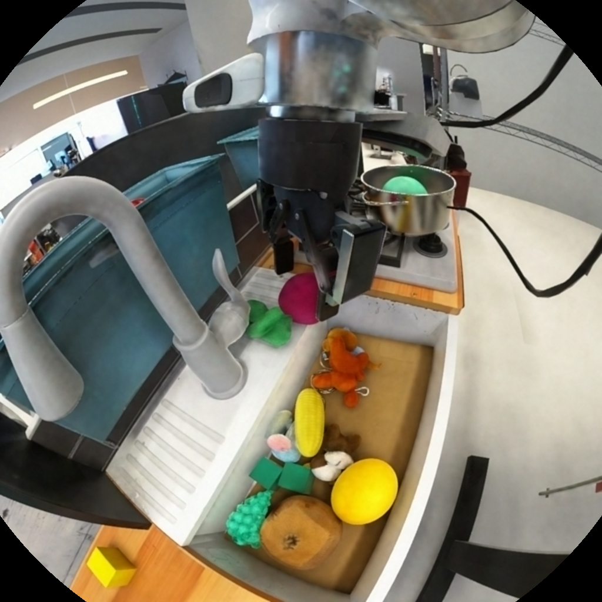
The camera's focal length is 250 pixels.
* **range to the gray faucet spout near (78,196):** 8 centimeters.
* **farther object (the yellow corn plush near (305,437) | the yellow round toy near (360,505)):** The yellow corn plush.
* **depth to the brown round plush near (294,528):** 16 centimeters.
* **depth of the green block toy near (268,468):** 23 centimeters.
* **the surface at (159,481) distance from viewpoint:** 16 centimeters.
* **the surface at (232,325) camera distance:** 21 centimeters.
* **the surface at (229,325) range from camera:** 21 centimeters.
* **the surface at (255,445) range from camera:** 24 centimeters.
